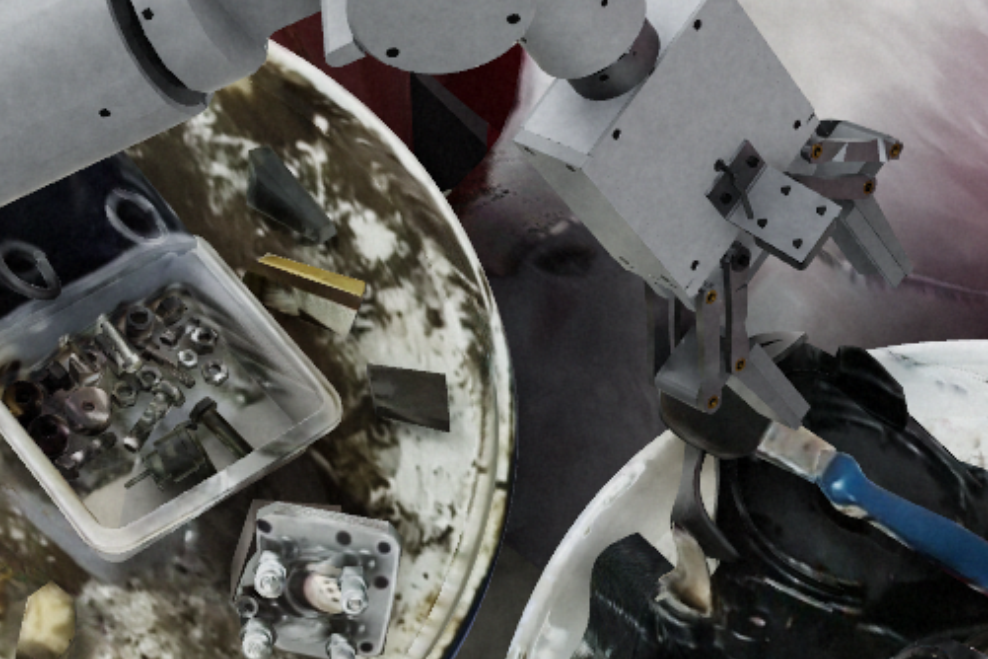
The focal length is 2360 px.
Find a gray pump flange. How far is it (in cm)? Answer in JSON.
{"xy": [290, 592], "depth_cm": 111.4}
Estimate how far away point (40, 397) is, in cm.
119.3
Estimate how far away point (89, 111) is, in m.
0.804
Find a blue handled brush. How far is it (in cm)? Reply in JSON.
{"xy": [961, 559], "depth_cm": 108.6}
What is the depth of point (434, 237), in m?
1.295
